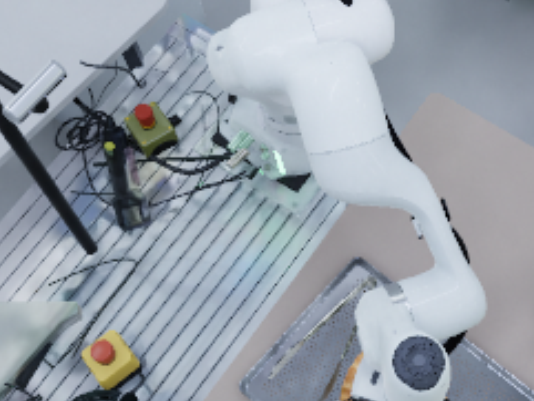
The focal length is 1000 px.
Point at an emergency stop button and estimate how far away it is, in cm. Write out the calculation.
Pixel: (151, 120)
Edges: (140, 104), (170, 148)
Apparent size = sqrt((170 - 140)^2 + (148 - 104)^2) = 53 px
True size ≈ 10.7 cm
Depth = focal length * true size / apparent size = 1000 * 10.7 / 53 = 201.9 cm
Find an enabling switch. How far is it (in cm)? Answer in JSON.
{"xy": [125, 165], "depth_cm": 190.5}
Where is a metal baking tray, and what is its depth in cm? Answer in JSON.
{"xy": [269, 362], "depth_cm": 166.7}
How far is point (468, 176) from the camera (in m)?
1.80
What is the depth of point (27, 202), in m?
1.91
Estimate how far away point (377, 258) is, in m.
1.74
